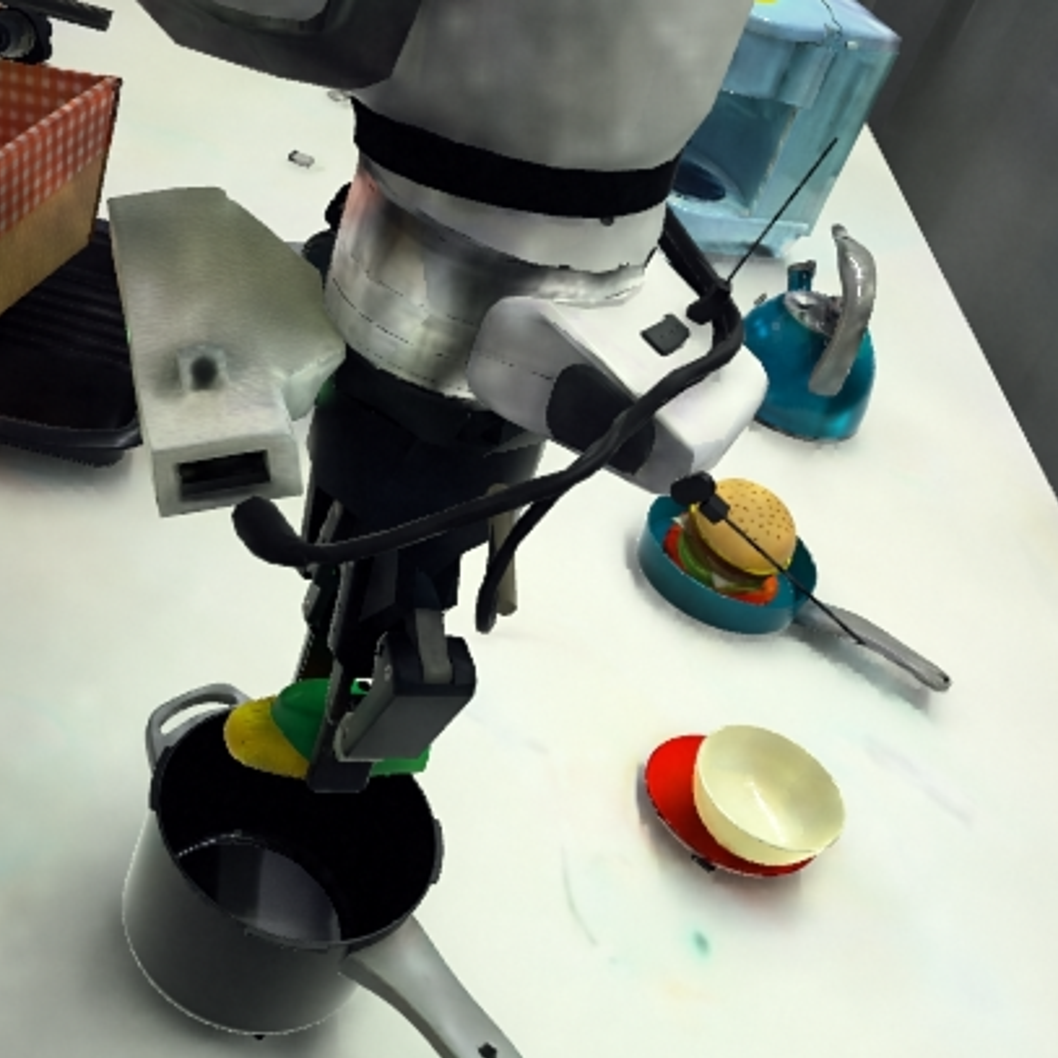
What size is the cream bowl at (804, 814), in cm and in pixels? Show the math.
True span: about 8.1 cm
Edge pixels: (705, 738), (819, 852)
Apparent span = sqrt((819 - 705)^2 + (852 - 738)^2) = 161 px
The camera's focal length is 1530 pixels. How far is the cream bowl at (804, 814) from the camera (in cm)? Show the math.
Depth = focal length * true span / apparent span = 1530 * 8.1 / 161 = 77.0 cm
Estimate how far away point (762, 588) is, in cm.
95.0
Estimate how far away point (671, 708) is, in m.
0.855
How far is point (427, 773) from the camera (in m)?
0.759
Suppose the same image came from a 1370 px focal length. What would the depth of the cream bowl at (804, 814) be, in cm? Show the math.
Depth = focal length * true span / apparent span = 1370 * 8.1 / 161 = 68.9 cm
